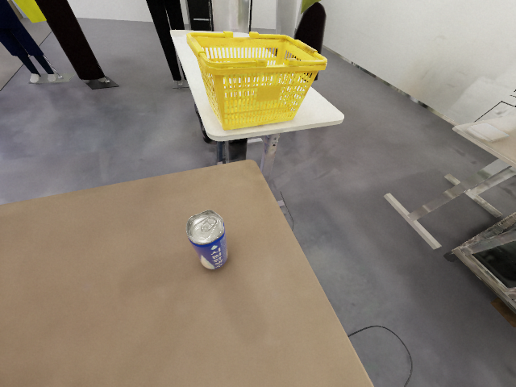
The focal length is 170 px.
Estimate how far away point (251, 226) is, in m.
0.39
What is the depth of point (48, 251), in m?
0.32
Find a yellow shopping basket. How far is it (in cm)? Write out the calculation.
Position in the image: (262, 103)
Endpoints: (256, 32), (258, 124)
Size in the image = √((258 - 256)² + (124 - 32)²) = 92 px
Real size ≈ 29.2 cm
Depth = focal length × real size / size in the image = 170 × 29.2 / 92 = 54.0 cm
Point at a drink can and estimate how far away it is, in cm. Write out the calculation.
Position in the image: (212, 240)
Endpoints: (192, 247), (225, 234)
Size in the image = √((225 - 192)² + (247 - 234)²) = 35 px
Real size ≈ 4.7 cm
Depth = focal length × real size / size in the image = 170 × 4.7 / 35 = 22.8 cm
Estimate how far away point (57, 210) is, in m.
0.36
